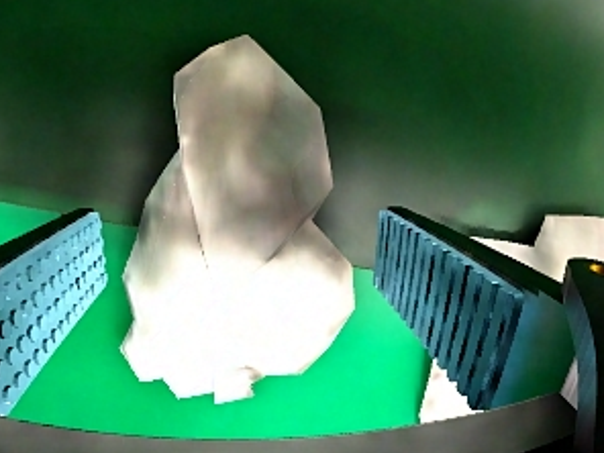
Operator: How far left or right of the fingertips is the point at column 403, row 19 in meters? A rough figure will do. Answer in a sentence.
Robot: For the fingers to line up with the point at column 403, row 19, the hand should shift 0.06 m to the right.
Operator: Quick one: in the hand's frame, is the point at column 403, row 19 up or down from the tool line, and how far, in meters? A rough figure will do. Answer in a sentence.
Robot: For the arm to point straight at the point at column 403, row 19, its up/down shift in the end effector's frame is 0.07 m up.
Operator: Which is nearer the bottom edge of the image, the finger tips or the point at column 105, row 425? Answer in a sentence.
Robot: The point at column 105, row 425 is nearer the bottom of the image than the finger tips.
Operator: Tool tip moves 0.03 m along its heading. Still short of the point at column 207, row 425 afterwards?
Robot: No.
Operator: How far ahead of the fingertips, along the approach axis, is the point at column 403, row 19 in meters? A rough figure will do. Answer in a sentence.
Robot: The fingertips would come level with the point at column 403, row 19 after a forward move of 0.02 m.
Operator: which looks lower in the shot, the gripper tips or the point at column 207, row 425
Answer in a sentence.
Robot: The point at column 207, row 425 is lower in the shot.
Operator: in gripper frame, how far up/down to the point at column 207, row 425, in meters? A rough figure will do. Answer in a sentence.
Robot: The up/down offset of the point at column 207, row 425 from the tool axis, in the end effector's frame, is 0.09 m down.
